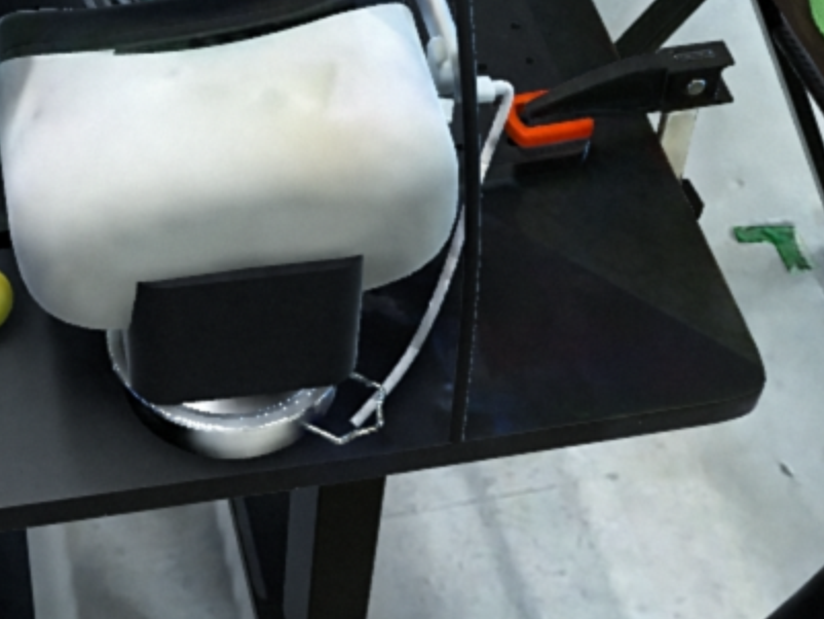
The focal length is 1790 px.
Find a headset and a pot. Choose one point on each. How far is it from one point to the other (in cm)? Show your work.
Headset: pixel (290, 192), depth ≈ 62.7 cm
Pot: pixel (243, 418), depth ≈ 69.8 cm
Offset in the image plane ≈ 8.5 cm
Depth offset = 69.8 - 62.7 = 7.1 cm
Straight-line distance = sqrt(offset in the image plane^2 + depth offset^2) = sqrt(8.5^2 + 7.1^2) = 11.1 cm
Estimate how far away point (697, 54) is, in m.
0.823
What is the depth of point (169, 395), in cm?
69.0
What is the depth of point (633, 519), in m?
1.582
